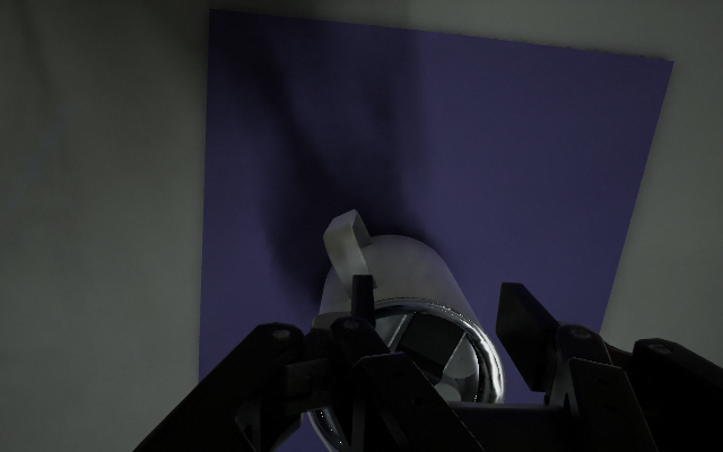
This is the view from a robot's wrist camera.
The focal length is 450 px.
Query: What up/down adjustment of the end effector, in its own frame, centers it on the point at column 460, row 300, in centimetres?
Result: 1.4cm down
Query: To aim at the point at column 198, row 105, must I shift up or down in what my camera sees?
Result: up
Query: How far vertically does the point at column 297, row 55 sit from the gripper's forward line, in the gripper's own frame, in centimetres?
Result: 9.8cm up
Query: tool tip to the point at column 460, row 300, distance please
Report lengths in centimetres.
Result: 3.8cm
